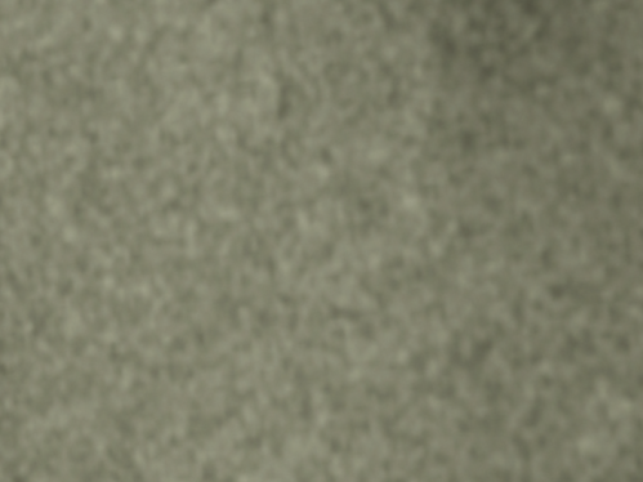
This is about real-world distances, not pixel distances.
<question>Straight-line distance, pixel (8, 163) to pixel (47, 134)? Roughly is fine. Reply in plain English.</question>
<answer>1 inch or so.</answer>
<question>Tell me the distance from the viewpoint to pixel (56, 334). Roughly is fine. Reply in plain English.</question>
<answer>It's roughly 38 inches from the lens.</answer>
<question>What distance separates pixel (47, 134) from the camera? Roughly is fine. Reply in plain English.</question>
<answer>Estimated at 38 inches.</answer>
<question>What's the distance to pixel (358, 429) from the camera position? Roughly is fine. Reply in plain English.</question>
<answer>I'd say 35 inches.</answer>
